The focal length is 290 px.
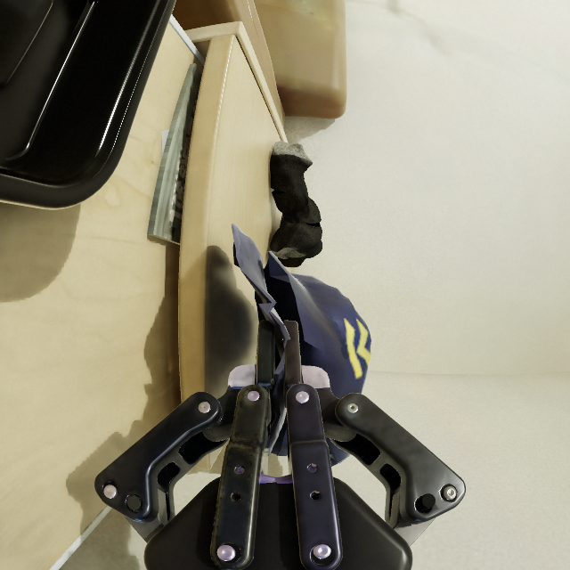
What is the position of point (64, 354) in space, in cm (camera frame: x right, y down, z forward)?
(-10.9, 3.5, 11.2)

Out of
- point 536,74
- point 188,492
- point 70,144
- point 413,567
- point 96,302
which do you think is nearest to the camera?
point 70,144

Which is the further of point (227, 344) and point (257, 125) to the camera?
point (257, 125)

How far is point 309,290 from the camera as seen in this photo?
224 mm

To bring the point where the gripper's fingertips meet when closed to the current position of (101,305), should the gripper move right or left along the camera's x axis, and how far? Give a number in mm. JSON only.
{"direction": "left", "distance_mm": 101}

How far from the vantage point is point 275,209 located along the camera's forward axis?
17.57 inches

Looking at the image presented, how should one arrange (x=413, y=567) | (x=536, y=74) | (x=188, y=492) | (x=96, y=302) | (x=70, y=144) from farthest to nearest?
(x=536, y=74) → (x=188, y=492) → (x=413, y=567) → (x=96, y=302) → (x=70, y=144)

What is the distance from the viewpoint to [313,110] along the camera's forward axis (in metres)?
0.642

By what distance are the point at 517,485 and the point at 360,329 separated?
36.3 cm

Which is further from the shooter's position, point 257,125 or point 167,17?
point 257,125

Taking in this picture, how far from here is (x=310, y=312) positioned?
0.178m

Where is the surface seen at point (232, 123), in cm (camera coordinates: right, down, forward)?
(-4.3, -13.3, 21.2)

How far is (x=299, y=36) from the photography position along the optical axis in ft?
1.761

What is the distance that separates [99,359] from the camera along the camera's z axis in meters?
0.139

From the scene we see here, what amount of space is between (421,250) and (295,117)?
1.640 feet

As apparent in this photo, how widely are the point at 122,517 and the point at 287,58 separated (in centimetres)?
86.0

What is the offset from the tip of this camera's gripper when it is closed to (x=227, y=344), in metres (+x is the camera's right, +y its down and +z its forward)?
(-0.051, 0.030, 0.116)

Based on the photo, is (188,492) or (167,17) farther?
(188,492)

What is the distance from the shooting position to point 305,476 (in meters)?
0.074

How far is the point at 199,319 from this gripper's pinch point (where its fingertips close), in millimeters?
82

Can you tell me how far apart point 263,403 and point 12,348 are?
0.107 metres

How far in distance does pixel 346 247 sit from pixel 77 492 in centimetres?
70.9

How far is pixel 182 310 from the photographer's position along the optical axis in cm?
20.3

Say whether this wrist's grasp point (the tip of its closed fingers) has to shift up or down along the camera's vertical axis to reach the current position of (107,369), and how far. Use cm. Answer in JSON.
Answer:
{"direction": "down", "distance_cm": 2.6}

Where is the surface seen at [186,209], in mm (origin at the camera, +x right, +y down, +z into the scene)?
(-70, -54, 194)

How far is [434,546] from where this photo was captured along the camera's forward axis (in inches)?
7.14

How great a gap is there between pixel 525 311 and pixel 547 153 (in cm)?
53.9
